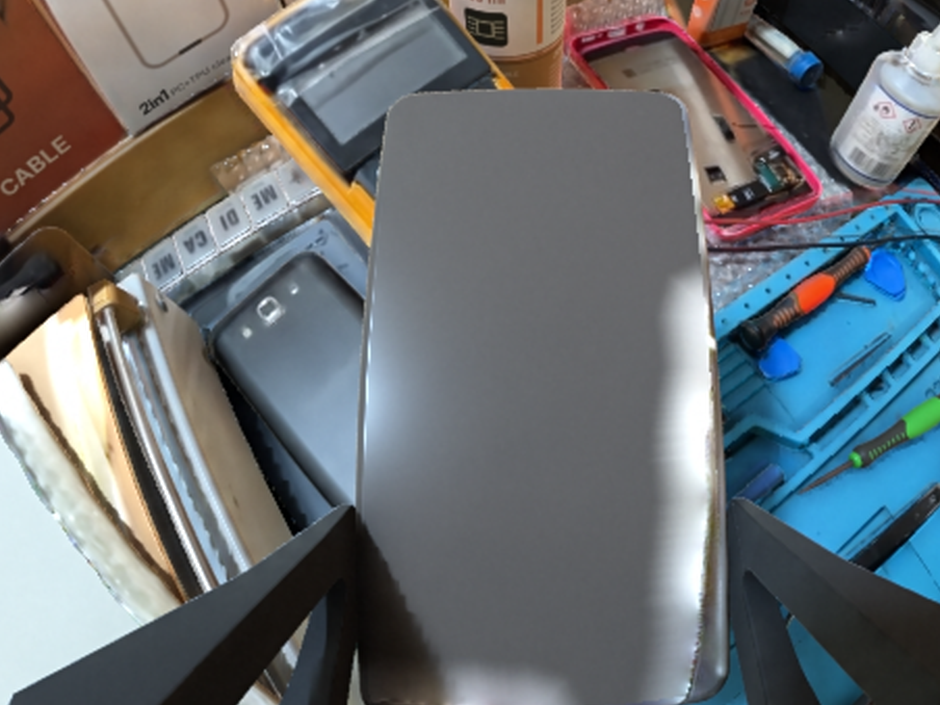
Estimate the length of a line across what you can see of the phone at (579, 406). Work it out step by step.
Real size ~ 7.2 cm
Endpoints: (358, 406), (721, 406)
Size in the image = 721 - 358 = 363 px
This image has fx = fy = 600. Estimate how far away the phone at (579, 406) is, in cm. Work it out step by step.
Distance from the camera = focal length * real size / size in the image = 600 * 7.2 / 363 = 11.9 cm
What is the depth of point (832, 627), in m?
0.07
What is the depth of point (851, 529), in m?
0.25
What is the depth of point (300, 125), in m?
0.20
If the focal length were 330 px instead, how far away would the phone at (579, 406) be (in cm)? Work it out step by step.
Distance from the camera = focal length * real size / size in the image = 330 * 7.2 / 363 = 6.5 cm
